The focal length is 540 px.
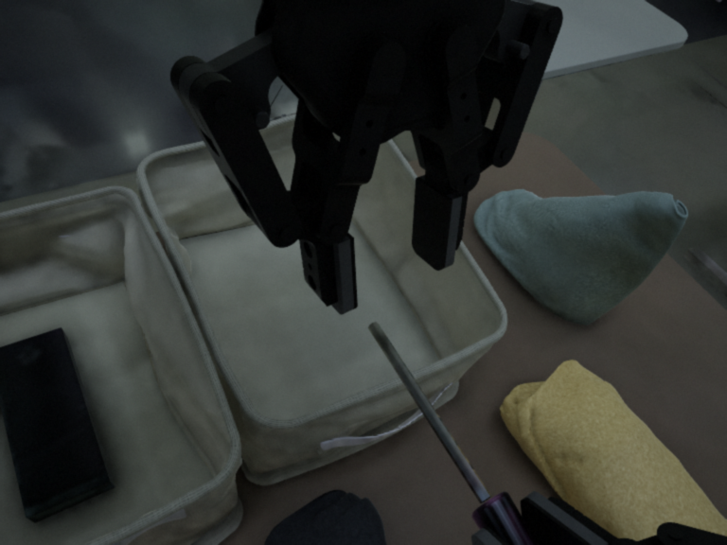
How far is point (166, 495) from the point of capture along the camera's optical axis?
435mm

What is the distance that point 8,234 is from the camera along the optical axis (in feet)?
1.511

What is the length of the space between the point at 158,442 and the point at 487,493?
1.059 feet

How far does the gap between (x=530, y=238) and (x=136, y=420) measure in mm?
427

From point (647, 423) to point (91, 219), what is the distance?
1.856ft

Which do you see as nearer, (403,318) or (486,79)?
(486,79)

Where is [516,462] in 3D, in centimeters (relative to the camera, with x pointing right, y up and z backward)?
(14.0, -17.4, -49.8)

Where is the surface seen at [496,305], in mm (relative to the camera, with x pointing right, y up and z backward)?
(107, -26, -434)

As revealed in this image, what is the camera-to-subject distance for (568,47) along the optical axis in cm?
98.6

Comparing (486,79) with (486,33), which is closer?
(486,33)

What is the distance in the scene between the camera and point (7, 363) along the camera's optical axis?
0.461 meters

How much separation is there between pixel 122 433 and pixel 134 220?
0.183 meters

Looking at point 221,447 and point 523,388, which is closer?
point 221,447

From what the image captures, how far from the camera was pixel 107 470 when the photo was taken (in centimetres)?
42.7

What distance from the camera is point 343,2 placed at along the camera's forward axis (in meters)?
0.146

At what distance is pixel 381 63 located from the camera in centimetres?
15.2

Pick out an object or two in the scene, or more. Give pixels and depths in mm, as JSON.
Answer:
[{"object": "black bar", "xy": [54, 470], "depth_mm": 417}, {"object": "screwdriver", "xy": [515, 529], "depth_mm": 222}, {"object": "pale teal folded towel", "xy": [574, 249], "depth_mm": 529}]

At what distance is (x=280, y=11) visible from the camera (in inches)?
5.63
